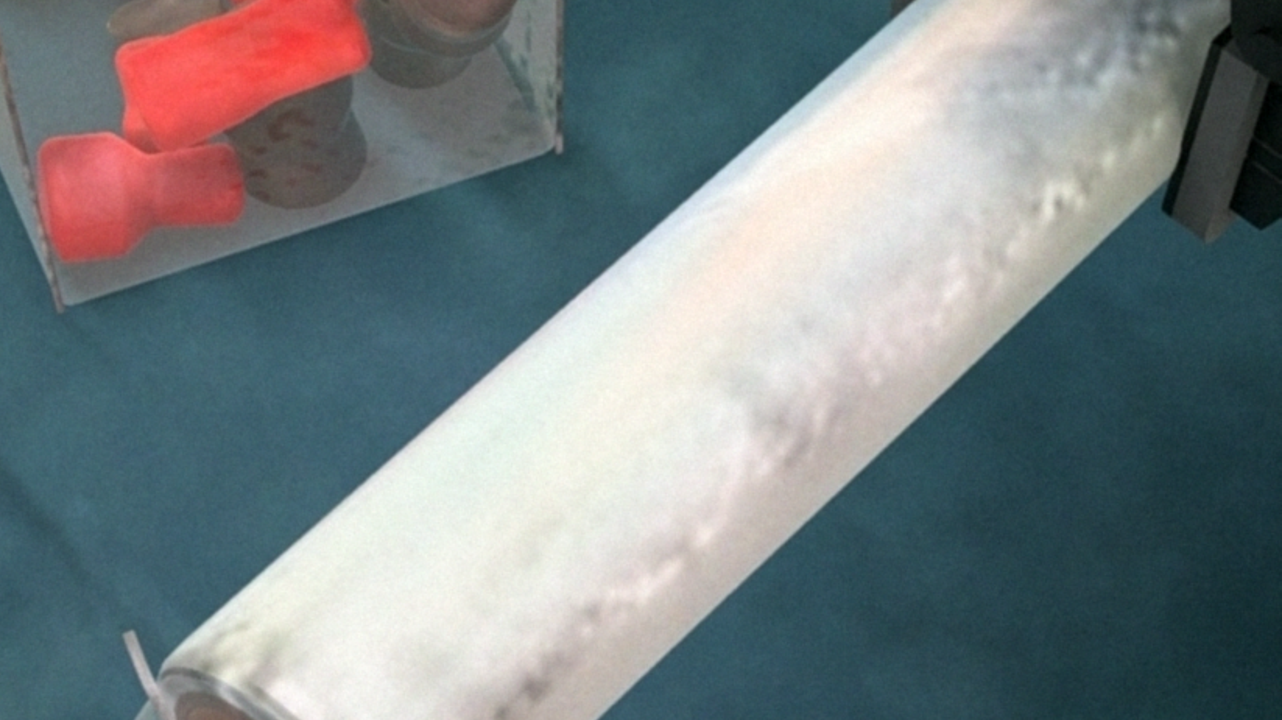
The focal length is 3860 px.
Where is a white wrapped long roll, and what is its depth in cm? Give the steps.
Location: (812, 349)
Endpoints: (571, 302), (773, 553)
Size in pixels = √((773 - 571)² + (553 - 302)²) = 322 px
Real size ≈ 3.6 cm
Distance = focal length × real size / size in pixels = 3860 × 3.6 / 322 = 43.2 cm
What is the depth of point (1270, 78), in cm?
43.6
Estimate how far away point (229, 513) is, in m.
0.55
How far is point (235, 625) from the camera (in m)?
0.41
